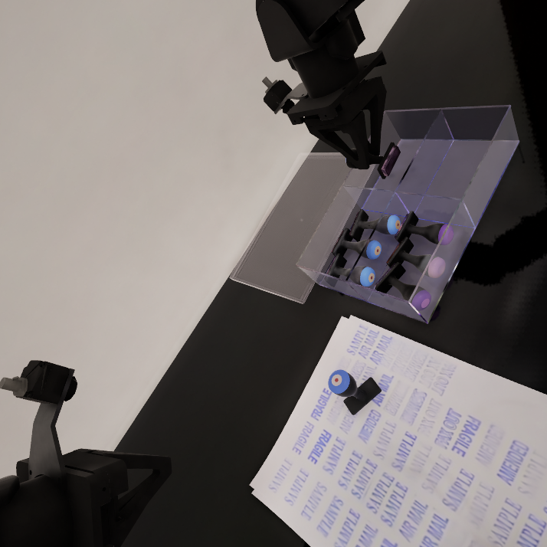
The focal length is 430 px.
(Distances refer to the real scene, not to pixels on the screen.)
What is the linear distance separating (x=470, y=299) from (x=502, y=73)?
0.313 m

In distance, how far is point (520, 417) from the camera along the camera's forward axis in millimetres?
346

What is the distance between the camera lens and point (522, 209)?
431mm

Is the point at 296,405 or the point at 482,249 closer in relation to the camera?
the point at 482,249

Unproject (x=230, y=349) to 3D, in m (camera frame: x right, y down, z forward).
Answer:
(-0.058, 0.104, 0.584)

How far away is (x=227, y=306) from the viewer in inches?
24.82

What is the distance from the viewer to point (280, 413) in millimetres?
488

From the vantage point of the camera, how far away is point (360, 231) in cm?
53.4

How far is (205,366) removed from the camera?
598 mm

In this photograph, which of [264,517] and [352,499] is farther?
[264,517]

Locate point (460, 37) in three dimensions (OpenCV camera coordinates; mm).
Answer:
(270, -339, 609)

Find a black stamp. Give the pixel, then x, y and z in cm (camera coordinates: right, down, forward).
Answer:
(389,157), at (12.9, -12.9, 47.1)

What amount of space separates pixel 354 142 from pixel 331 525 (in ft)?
1.244

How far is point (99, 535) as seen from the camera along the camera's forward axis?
0.866ft

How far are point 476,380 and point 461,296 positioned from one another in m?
0.087

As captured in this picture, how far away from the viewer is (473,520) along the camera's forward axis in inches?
13.05

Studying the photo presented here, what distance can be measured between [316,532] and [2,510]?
0.267m

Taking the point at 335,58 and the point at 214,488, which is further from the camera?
the point at 214,488
